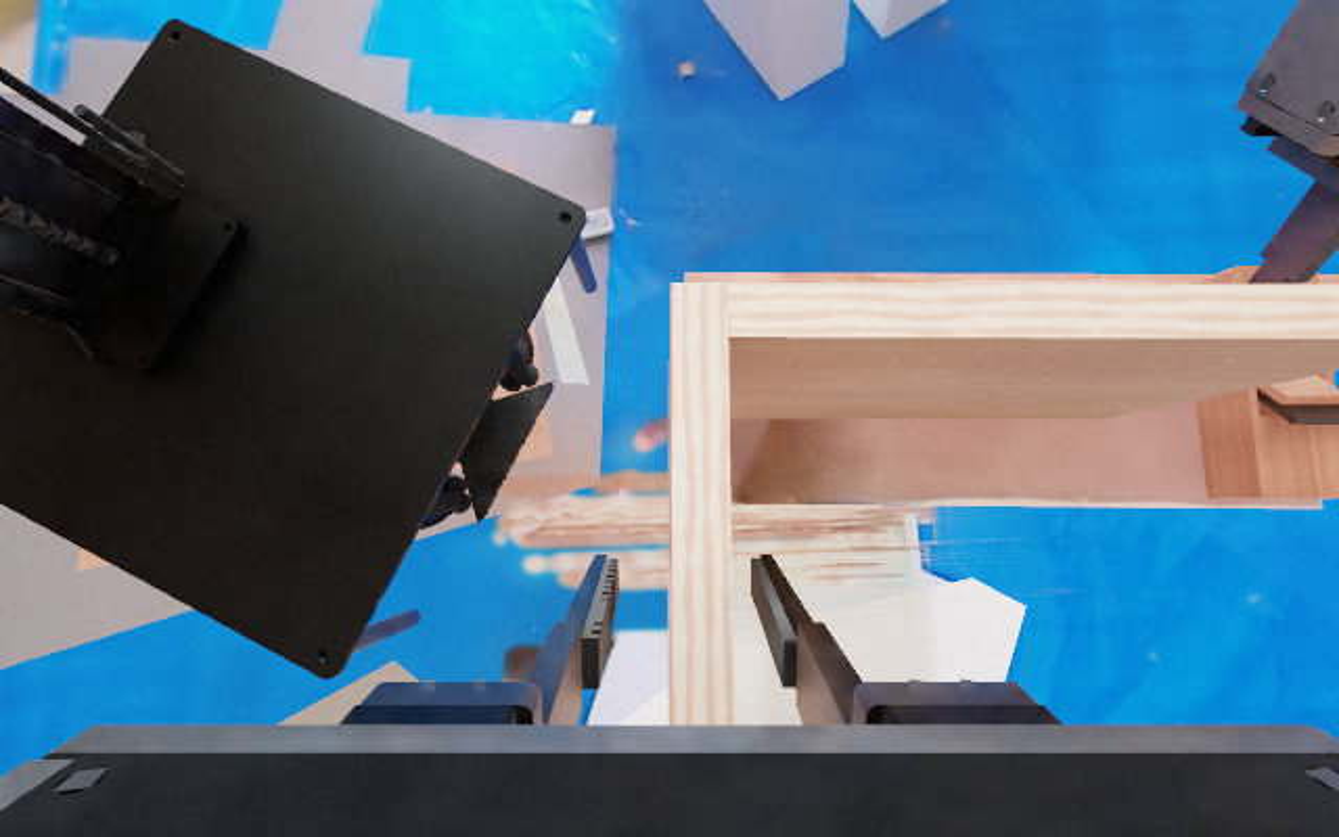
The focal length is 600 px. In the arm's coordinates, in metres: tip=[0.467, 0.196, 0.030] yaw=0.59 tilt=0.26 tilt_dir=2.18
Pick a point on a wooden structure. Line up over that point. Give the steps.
Wooden structure: pixel (963, 461)
Going straight down, the gripper lands at: (679, 551)
Gap right in the image ≈ 0.140 m
Gap up in the image ≈ 0.044 m
Image right, in the arm's axes = (cos(yaw), sin(yaw)) = (cos(0.59), sin(0.59)) = (0.831, 0.556)
Image up, in the arm's axes = (-sin(yaw), cos(yaw)) = (-0.556, 0.831)
Move = gap right * image right + gap up * image up = 0.140 * (0.831, 0.556) + 0.044 * (-0.556, 0.831) = (0.092, 0.114) m
New position = tip + move = (0.467, 0.196) + (0.092, 0.114) = (0.559, 0.310) m
Length of the move = sqrt(0.092^2 + 0.114^2) = 0.146 m
Lined up already (within 0.02 m)? 0.146 >= 0.02, so no
